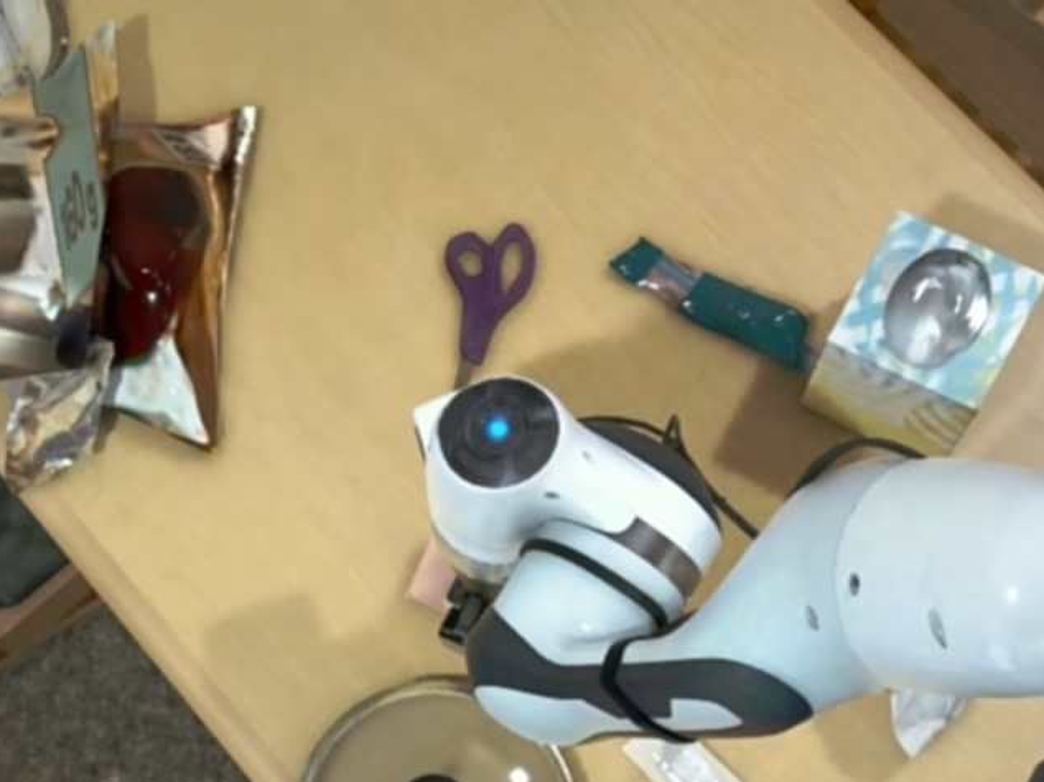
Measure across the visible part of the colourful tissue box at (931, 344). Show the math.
Physical size: about 11.2 cm
Edge pixels: (848, 301), (994, 378)
Size in pixels = sqrt((994 - 848)^2 + (378 - 301)^2) = 165 px
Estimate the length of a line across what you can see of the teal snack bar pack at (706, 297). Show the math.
Physical size: about 16.6 cm
Edge pixels: (618, 255), (815, 349)
Size in pixels = sqrt((815 - 618)^2 + (349 - 255)^2) = 218 px
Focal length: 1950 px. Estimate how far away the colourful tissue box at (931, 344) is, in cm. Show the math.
Distance from the camera = focal length * physical size / size in pixels = 1950 * 11.2 / 165 = 132.4 cm
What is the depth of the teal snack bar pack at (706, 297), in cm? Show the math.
Distance from the camera = focal length * physical size / size in pixels = 1950 * 16.6 / 218 = 148.5 cm
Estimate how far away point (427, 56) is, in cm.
156.6
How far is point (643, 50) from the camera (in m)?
1.550
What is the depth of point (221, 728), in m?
1.461
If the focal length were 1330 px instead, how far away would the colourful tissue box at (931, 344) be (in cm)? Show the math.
Distance from the camera = focal length * physical size / size in pixels = 1330 * 11.2 / 165 = 90.3 cm
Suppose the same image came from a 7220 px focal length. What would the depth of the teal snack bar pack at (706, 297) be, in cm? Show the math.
Distance from the camera = focal length * physical size / size in pixels = 7220 * 16.6 / 218 = 549.8 cm
